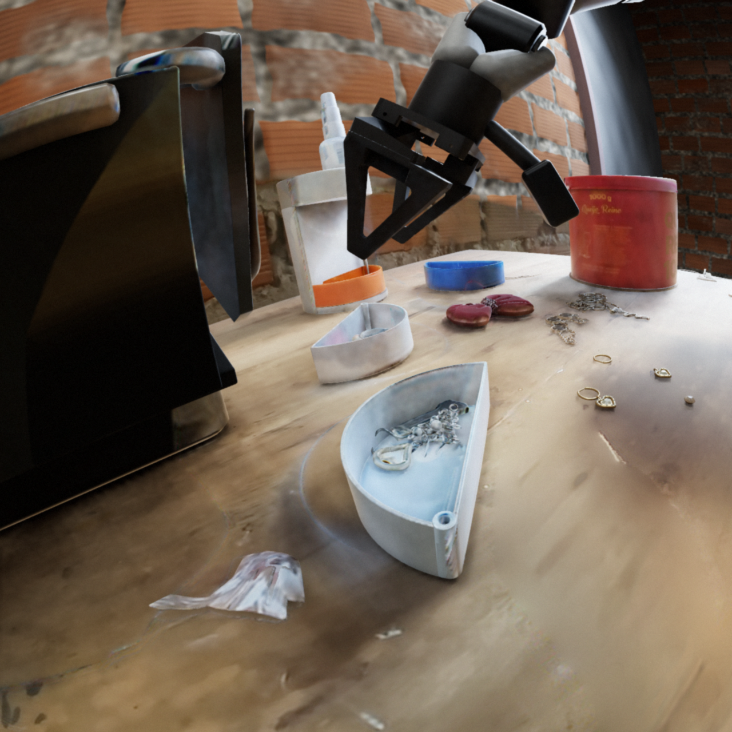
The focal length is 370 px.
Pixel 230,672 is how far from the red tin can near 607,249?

16 inches

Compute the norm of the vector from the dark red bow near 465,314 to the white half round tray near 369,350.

4 inches

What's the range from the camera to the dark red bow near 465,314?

11 inches

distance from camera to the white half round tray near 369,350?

9 inches

